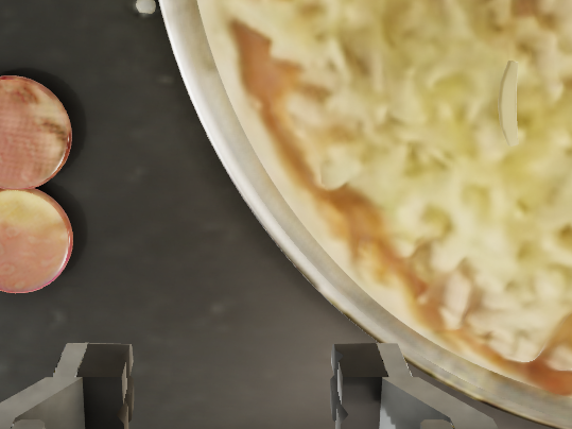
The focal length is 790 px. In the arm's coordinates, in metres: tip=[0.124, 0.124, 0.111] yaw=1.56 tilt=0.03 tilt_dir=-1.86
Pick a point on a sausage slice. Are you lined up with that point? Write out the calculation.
Sausage slice: pixel (30, 224)
Spot straight below the gripper: (237, 260)
Offset right in the image ≈ -0.063 m
Offset up in the image ≈ 0.012 m
Image right, in the arm's axes = (cos(yaw), sin(yaw)) = (cos(1.56), sin(1.56)) = (0.011, 1.000)
Image up, in the arm's axes = (-sin(yaw), cos(yaw)) = (-1.000, 0.011)
Move = offset right × image right + offset up × image up = -0.063 × (0.011, 1.000) + 0.012 × (-1.000, 0.011) = (-0.013, -0.063) m
Goal = tip + move = (0.124, 0.124) + (-0.013, -0.063) = (0.111, 0.061) m
Length of the move = √((-0.013)² + (-0.063)²) = 0.064 m
Lined up (within 0.02 m)? 0.064 ≥ 0.02, so no
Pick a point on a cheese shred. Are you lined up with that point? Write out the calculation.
Cheese shred: pixel (510, 100)
Spot straight below the gripper: (237, 260)
Offset right in the image ≈ 0.072 m
Offset up in the image ≈ 0.055 m
Image right, in the arm's axes = (cos(yaw), sin(yaw)) = (cos(1.56), sin(1.56)) = (0.011, 1.000)
Image up, in the arm's axes = (-sin(yaw), cos(yaw)) = (-1.000, 0.011)
Move = offset right × image right + offset up × image up = 0.072 × (0.011, 1.000) + 0.055 × (-1.000, 0.011) = (-0.054, 0.073) m
Goal = tip + move = (0.124, 0.124) + (-0.054, 0.073) = (0.070, 0.197) m
Length of the move = √((-0.054)² + 0.073²) = 0.091 m
Lined up (within 0.02 m)? 0.091 ≥ 0.02, so no
